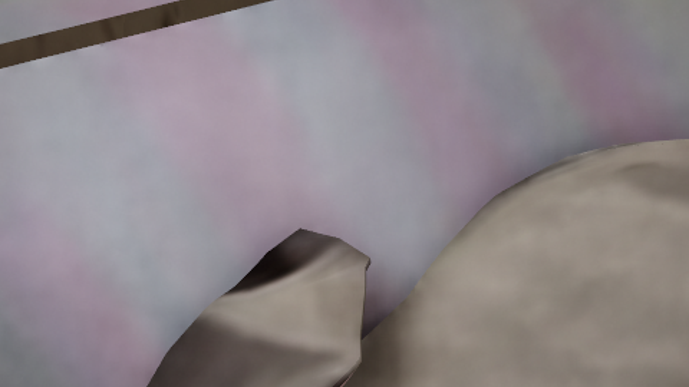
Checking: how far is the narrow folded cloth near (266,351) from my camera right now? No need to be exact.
approximately 14 in
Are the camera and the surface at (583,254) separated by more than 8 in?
yep
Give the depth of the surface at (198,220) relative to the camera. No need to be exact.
approximately 15 in
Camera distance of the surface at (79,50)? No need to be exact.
approximately 15 in
